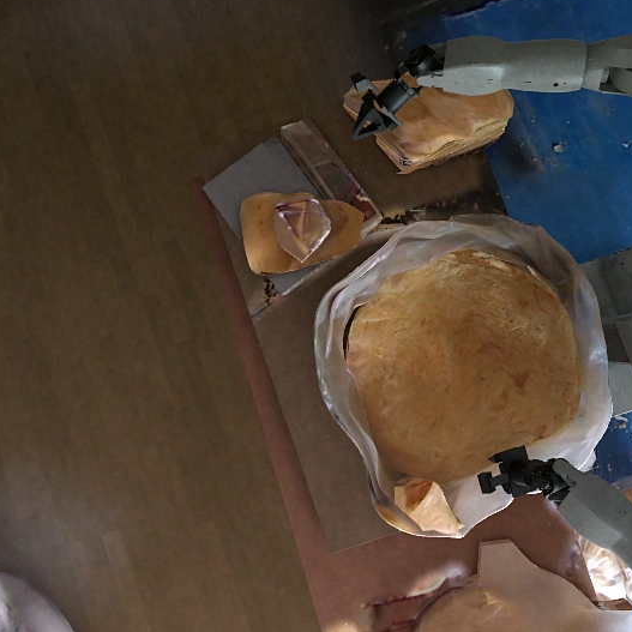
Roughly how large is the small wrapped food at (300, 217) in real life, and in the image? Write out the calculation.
True size ~ 14.1 cm
Edges: (279, 242), (317, 200)
Size in the image = sqrt((317 - 279)**2 + (242 - 200)**2) = 57 px
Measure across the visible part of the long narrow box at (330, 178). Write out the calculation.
True size ~ 34.2 cm
Edges: (290, 124), (370, 231)
Size in the image = sqrt((370 - 290)**2 + (231 - 124)**2) = 134 px
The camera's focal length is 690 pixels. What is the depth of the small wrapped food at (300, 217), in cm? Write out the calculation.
Depth = focal length * true size / size in the image = 690 * 14.1 / 57 = 170.7 cm
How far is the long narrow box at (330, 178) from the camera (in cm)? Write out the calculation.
Depth = focal length * true size / size in the image = 690 * 34.2 / 134 = 176.1 cm
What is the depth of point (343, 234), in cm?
165.0
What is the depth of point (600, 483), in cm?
140.5
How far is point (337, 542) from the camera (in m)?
1.729
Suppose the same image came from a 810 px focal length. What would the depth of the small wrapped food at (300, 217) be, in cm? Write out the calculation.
Depth = focal length * true size / size in the image = 810 * 14.1 / 57 = 200.4 cm
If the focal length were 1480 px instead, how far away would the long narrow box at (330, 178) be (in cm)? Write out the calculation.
Depth = focal length * true size / size in the image = 1480 * 34.2 / 134 = 377.7 cm
